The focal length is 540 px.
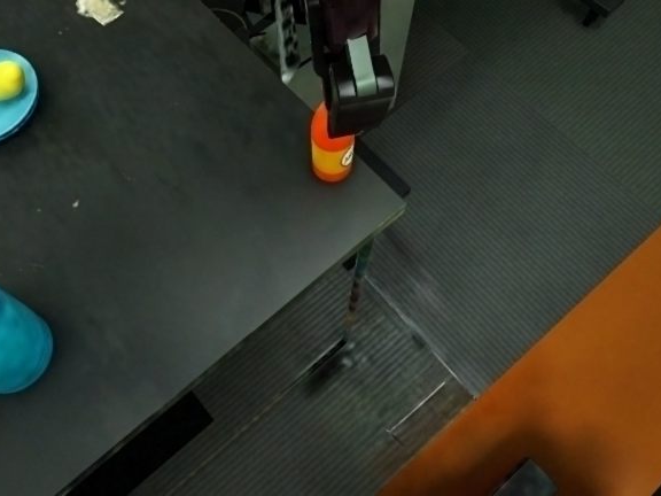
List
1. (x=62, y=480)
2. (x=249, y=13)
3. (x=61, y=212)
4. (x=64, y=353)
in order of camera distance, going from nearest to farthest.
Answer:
(x=62, y=480) → (x=64, y=353) → (x=61, y=212) → (x=249, y=13)

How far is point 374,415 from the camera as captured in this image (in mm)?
1102

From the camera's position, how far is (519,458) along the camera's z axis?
107.7cm

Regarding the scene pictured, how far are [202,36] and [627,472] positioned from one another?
1097 mm

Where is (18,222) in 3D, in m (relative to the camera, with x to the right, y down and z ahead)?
(-0.257, -0.021, 0.431)

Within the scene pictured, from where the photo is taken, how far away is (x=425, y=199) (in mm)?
1268

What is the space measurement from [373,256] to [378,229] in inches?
30.88

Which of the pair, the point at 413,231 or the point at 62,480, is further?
the point at 413,231

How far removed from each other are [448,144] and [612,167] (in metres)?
0.38

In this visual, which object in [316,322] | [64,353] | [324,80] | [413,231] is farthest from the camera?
[413,231]

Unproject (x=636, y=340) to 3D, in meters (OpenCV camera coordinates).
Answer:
(0.635, 0.192, 1.160)

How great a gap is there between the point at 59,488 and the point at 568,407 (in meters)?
1.01

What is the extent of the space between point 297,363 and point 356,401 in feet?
0.47

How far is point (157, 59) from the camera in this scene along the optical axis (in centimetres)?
48.8

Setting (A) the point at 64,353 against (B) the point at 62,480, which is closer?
(B) the point at 62,480

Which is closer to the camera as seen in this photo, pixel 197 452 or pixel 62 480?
pixel 62 480

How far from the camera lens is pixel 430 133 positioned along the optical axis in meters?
1.33

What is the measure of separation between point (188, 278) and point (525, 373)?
91.0 cm

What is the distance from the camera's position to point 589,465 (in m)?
1.07

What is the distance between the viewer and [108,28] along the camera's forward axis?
50.0 cm

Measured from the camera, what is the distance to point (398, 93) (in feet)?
4.49

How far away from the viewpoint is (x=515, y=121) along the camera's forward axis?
1.34m

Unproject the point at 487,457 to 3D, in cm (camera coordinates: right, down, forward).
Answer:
(30.6, 41.1, 107.6)
